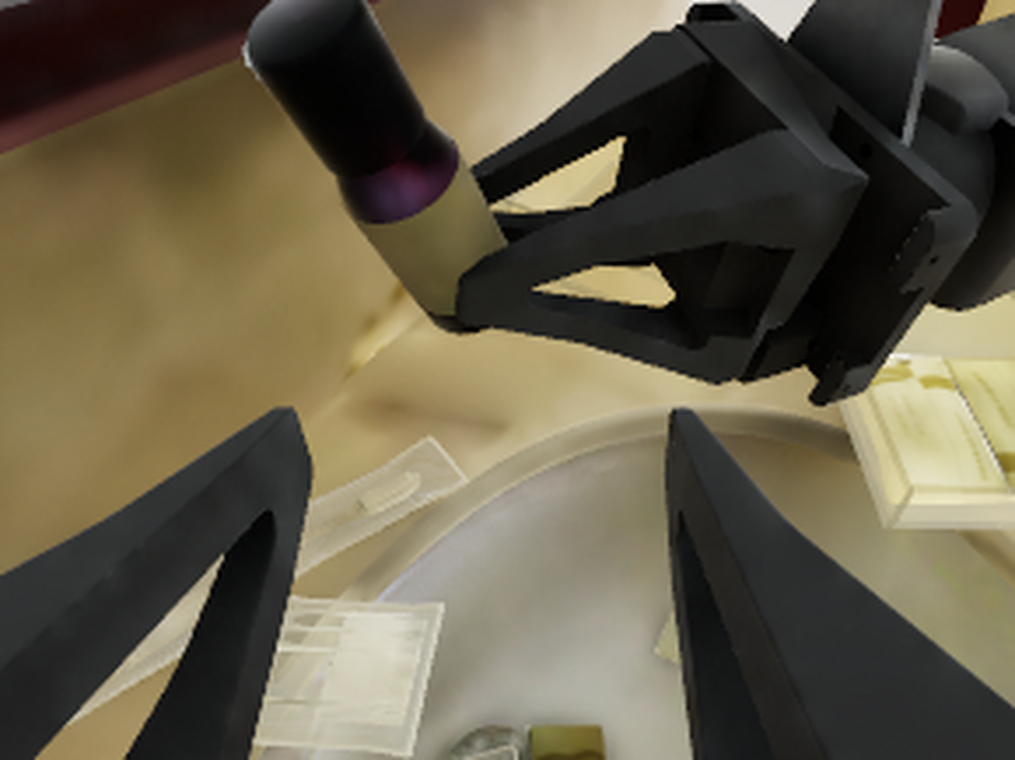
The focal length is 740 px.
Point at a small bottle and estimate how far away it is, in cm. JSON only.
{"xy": [414, 197], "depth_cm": 13.7}
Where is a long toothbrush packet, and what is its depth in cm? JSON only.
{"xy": [358, 506], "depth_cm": 33.5}
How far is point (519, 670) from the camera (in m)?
0.464
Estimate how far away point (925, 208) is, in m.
0.162
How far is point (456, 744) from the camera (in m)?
0.436
